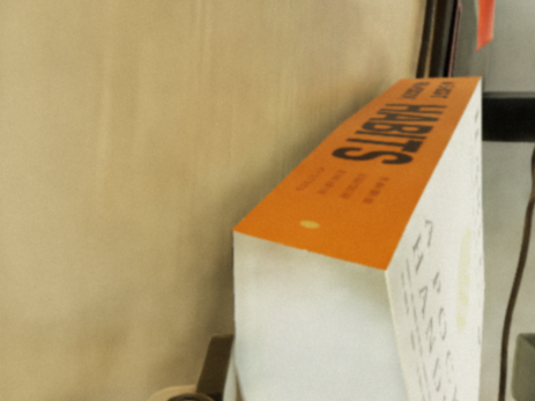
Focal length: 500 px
The lateral shift required before the jaws line up with the spot at 291,53 is 2.4 centimeters to the left.
In the gripper's frame, the spot at 291,53 sits relative to its pointing line, up or down, at 9.8 centimeters up.
Depth-wise, along the approach, the spot at 291,53 lies in front of the fingers by 5.1 centimeters.
